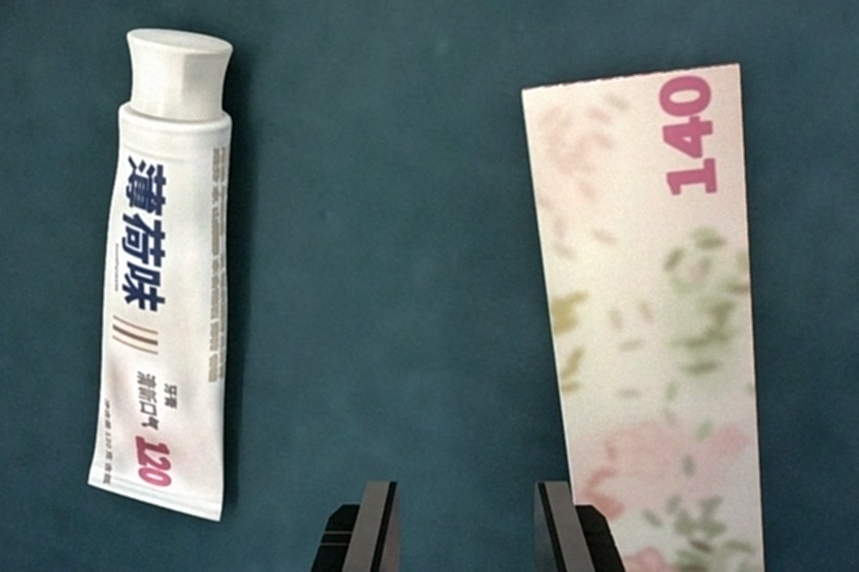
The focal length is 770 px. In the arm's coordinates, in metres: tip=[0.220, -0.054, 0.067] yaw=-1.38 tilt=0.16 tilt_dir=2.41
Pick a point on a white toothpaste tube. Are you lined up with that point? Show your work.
White toothpaste tube: pixel (166, 243)
Spot straight below the gripper: (504, 333)
Offset right in the picture: about -0.107 m
Offset up in the picture: about 0.038 m
Picture right, in the arm's axes = (cos(yaw), sin(yaw)) = (cos(-1.38), sin(-1.38)) = (0.190, -0.982)
Picture up, in the arm's axes = (-sin(yaw), cos(yaw)) = (0.982, 0.190)
Move = offset right * picture right + offset up * picture up = -0.107 * (0.190, -0.982) + 0.038 * (0.982, 0.190) = (0.017, 0.112) m
Target = tip + move = (0.220, -0.054) + (0.017, 0.112) = (0.237, 0.058) m
Length of the move = sqrt(0.017^2 + 0.112^2) = 0.113 m
Lined up (within 0.02 m)? 0.113 >= 0.02, so no
